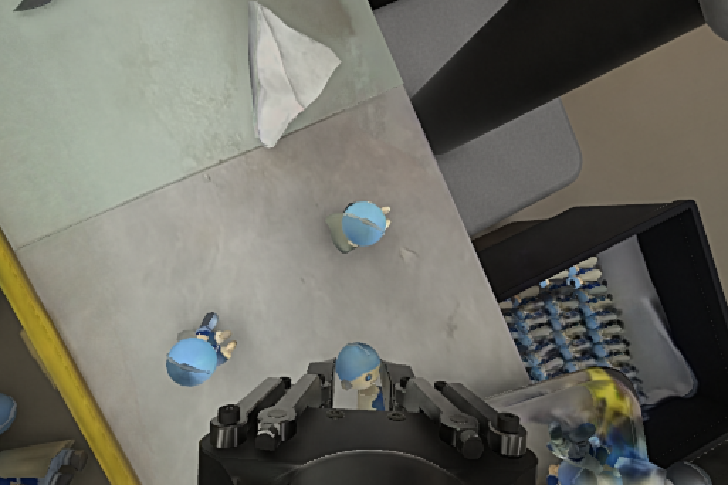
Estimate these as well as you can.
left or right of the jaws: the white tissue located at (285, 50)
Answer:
Left
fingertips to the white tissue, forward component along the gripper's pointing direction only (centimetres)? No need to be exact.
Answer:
About 4 centimeters
